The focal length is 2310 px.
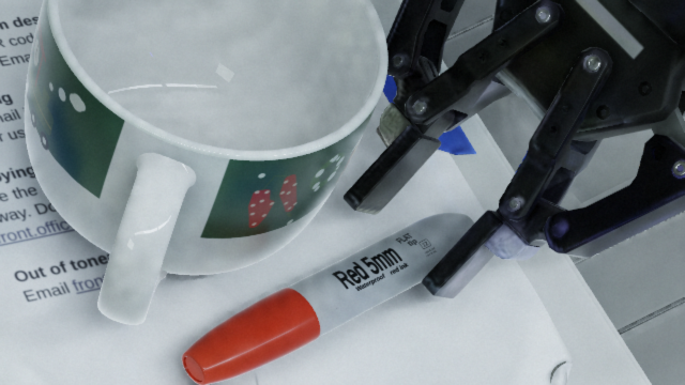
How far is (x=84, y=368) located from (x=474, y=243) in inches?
5.70

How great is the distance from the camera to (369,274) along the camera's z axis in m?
0.831

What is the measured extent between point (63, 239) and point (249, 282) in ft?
0.226

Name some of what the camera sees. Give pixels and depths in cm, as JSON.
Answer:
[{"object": "marker", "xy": [333, 287], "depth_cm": 82.1}]

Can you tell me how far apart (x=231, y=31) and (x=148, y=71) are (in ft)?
0.114

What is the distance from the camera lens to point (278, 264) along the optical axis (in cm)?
84.4

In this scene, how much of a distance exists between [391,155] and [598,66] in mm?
85

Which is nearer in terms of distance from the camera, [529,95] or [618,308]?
[529,95]

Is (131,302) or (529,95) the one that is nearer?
(131,302)

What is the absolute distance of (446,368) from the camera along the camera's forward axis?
836 mm

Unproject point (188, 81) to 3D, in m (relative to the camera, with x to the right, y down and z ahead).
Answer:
(-0.058, -0.042, 0.868)

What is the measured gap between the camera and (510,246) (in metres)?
0.816

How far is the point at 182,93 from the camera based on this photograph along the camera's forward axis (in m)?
0.868

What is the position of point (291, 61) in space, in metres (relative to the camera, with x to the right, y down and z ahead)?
(-0.019, -0.049, 0.855)

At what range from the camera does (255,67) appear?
864mm

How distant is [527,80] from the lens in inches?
32.14

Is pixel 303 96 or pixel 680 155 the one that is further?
pixel 303 96

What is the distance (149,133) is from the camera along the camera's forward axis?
2.445ft
